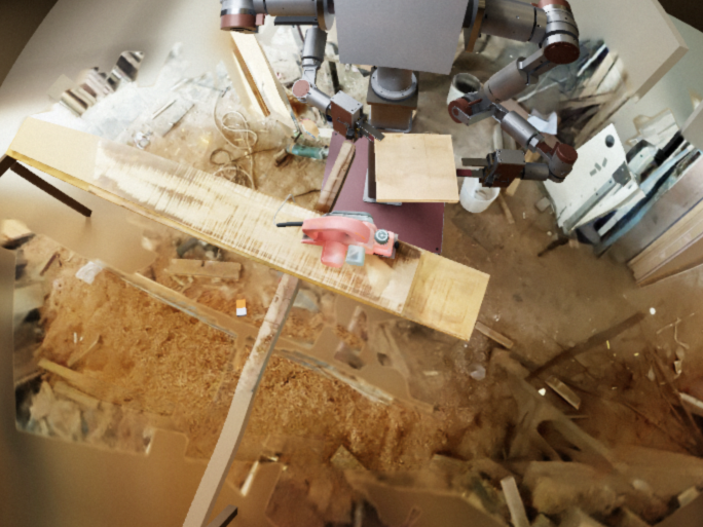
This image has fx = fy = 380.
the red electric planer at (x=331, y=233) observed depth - 102.7 centimetres.
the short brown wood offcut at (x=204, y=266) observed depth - 195.9 centimetres.
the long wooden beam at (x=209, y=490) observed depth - 94.2 centimetres.
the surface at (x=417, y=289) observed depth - 107.0 centimetres.
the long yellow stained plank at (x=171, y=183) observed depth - 116.7 centimetres.
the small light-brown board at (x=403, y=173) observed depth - 97.9 centimetres.
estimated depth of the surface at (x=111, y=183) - 118.2 centimetres.
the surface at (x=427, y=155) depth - 99.2 centimetres.
